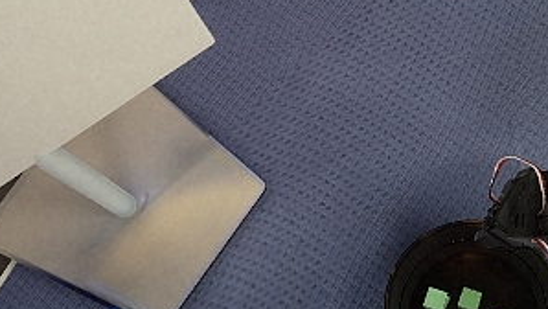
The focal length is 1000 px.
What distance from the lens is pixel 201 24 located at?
91.8 centimetres

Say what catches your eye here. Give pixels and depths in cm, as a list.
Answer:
- computer monitor (135, 203): 114.0 cm

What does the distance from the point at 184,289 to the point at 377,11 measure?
0.390 m

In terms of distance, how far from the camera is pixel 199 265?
1.111 m

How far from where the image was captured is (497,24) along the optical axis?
113.3 cm

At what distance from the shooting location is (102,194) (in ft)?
3.514

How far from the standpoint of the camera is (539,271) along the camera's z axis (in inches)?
39.06

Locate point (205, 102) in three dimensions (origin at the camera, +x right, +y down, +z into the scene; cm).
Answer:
(-8.0, -6.1, 117.9)

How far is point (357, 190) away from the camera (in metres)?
1.113

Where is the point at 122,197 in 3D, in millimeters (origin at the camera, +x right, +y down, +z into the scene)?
(-167, 48, 1109)

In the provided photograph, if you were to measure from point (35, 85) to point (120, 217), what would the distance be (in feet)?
1.053

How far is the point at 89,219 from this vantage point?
115.0 centimetres

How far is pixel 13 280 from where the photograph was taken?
116.5 cm
